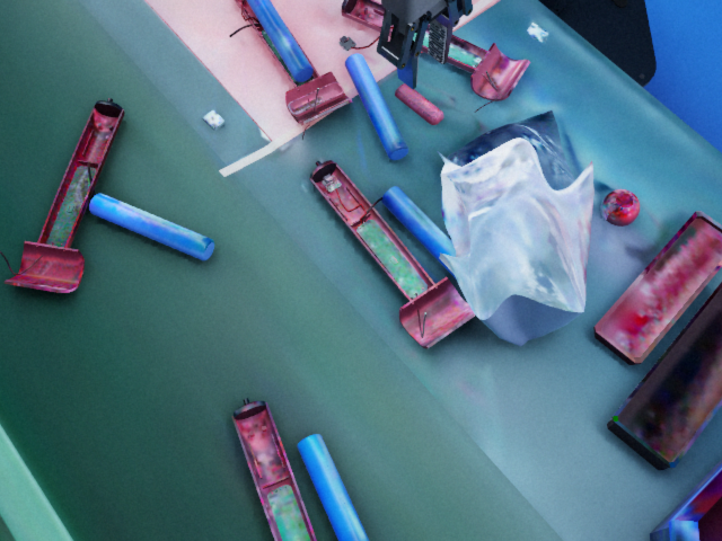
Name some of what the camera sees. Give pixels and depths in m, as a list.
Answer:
- red tray [662,293]: 0.766 m
- white plastic bag [517,272]: 0.664 m
- dark brown box [662,400]: 0.714 m

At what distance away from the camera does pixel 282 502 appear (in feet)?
2.268

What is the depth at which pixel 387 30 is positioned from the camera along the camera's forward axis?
2.436 feet

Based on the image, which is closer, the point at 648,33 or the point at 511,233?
the point at 511,233

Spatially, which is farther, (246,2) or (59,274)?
(246,2)

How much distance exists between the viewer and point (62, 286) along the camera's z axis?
0.789m

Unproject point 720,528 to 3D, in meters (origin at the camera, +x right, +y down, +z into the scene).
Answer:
(0.290, 0.208, 0.606)

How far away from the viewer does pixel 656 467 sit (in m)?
0.703

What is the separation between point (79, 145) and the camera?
85.5cm

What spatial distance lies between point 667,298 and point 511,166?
21.2cm

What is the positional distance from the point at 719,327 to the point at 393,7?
1.458ft

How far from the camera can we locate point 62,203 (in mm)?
830

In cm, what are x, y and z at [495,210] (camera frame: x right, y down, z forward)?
(12.6, -5.6, 70.2)

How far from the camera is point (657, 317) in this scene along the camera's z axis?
0.756 meters

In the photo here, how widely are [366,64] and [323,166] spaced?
0.489ft

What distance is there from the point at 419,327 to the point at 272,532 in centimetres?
24.2

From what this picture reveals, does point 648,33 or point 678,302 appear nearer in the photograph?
point 678,302

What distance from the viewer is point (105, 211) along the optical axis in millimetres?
812
